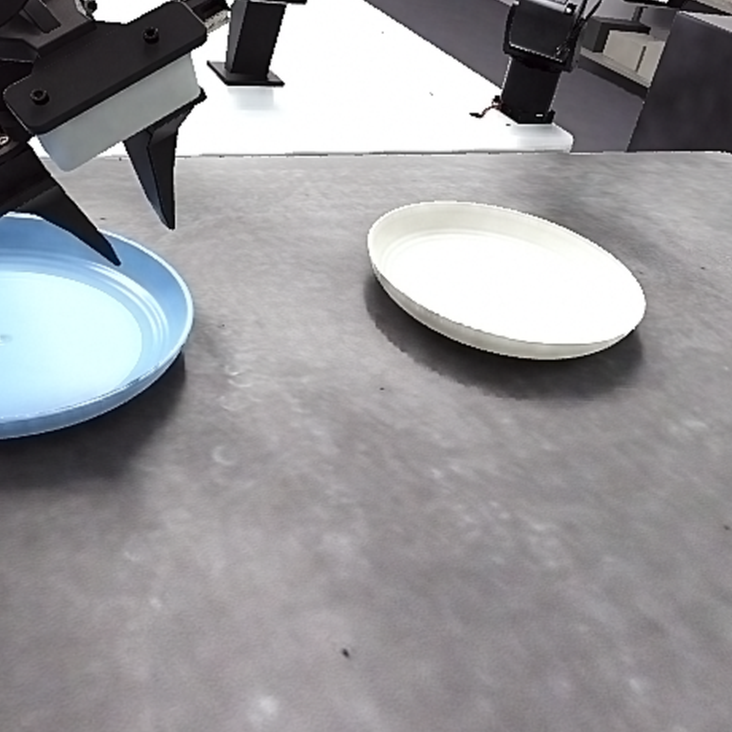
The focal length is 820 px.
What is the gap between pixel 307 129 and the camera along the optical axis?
0.790 m

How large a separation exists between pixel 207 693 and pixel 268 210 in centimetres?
41.3

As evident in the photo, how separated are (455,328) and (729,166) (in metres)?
0.632

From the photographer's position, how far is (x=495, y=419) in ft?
1.538

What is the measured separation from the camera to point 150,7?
1.019 metres

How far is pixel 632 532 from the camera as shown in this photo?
0.411m

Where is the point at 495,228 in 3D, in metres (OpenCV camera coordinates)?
(0.104, -0.110, 0.650)

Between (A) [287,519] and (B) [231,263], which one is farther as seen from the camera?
(B) [231,263]

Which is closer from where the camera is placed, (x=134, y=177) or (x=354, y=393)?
(x=354, y=393)

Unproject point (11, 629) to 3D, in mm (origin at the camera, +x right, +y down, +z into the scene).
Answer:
(-132, 98, 312)

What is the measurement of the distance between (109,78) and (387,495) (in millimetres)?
225

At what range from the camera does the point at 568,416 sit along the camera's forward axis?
1.587 ft

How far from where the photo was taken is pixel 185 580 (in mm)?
343

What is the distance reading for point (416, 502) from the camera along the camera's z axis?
0.403 metres

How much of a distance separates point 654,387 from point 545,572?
19.8cm

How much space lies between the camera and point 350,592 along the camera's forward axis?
351mm

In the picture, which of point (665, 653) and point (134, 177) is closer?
point (665, 653)
